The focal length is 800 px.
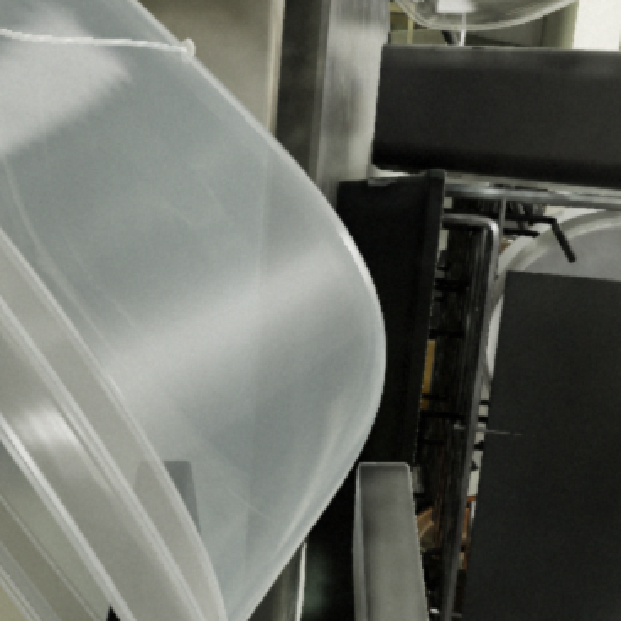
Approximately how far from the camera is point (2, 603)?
274mm

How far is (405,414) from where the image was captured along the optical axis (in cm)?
33.9

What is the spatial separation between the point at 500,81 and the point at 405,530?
10.86 inches

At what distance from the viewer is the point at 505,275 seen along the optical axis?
34.3 centimetres

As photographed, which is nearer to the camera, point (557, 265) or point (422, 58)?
point (422, 58)

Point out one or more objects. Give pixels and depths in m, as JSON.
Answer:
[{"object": "clear container", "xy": [93, 275], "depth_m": 0.081}, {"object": "black dish rack", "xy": [542, 518], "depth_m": 0.348}]

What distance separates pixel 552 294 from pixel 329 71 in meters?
0.140

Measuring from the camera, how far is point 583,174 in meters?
0.341

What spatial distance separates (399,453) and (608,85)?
0.575 ft

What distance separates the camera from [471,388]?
13.36 inches

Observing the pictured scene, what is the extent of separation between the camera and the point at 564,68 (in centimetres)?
33.4

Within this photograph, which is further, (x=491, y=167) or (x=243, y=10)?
(x=491, y=167)

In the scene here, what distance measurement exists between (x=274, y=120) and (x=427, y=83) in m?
0.120

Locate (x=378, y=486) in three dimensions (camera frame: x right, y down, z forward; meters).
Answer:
(0.009, 0.024, 0.105)

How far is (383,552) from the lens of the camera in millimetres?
97

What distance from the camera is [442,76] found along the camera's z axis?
0.340m

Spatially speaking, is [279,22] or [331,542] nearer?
[279,22]

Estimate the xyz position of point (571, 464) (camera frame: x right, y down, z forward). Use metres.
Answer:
(0.113, 0.067, 0.343)
